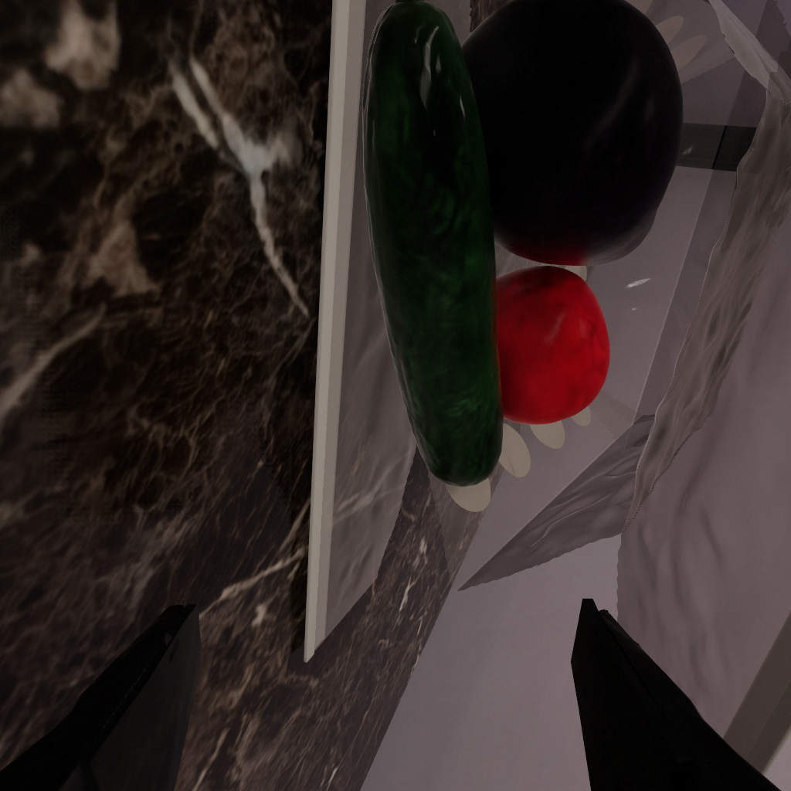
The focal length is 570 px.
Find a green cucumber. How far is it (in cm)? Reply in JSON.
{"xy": [436, 293], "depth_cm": 15.9}
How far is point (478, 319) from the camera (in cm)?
17.2
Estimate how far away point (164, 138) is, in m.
0.108
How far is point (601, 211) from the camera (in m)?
0.162
